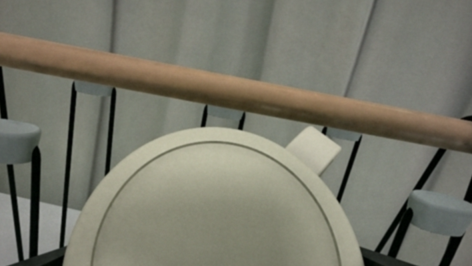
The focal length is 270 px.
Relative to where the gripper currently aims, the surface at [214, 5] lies 2 mm right and 148 mm up.
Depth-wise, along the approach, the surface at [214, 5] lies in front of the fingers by 155 mm.
